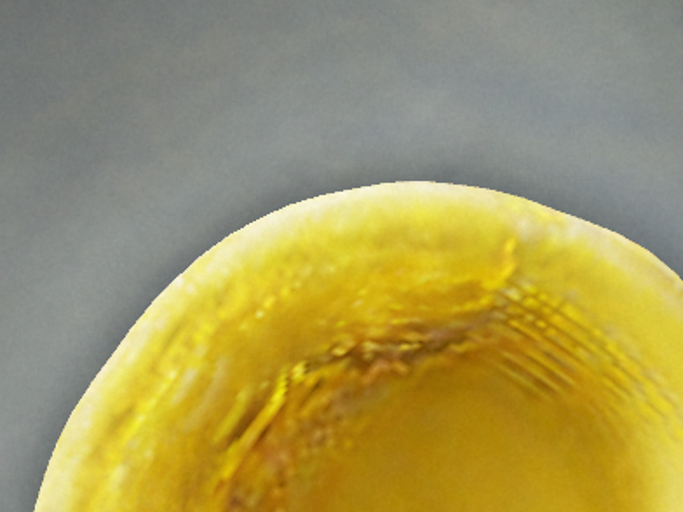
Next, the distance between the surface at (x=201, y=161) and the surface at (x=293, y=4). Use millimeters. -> 18 mm.
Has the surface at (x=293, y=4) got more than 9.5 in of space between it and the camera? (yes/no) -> No.
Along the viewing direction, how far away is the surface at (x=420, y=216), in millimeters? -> 113 mm.
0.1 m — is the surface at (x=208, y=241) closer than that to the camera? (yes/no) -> No.
